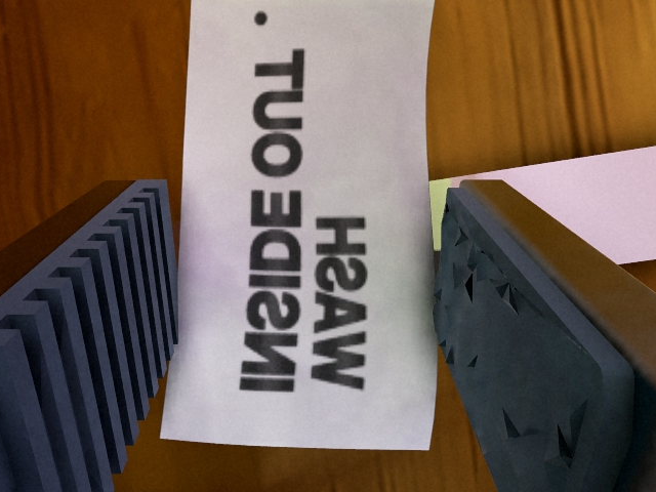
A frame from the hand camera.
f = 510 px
| the white tag at 320,129 depth value (centimeters) | 8 |
| pixel 106,170 range from camera (centimeters) | 13 |
| pixel 332,295 depth value (centimeters) | 8 |
| nearer the camera, pixel 303,188 or pixel 475,360 | pixel 475,360 |
| estimated 3D distance, pixel 387,483 to the white tag at 320,129 (centimeters) | 10 |
| sensor-to-pixel 359,453 distance (centimeters) | 13 |
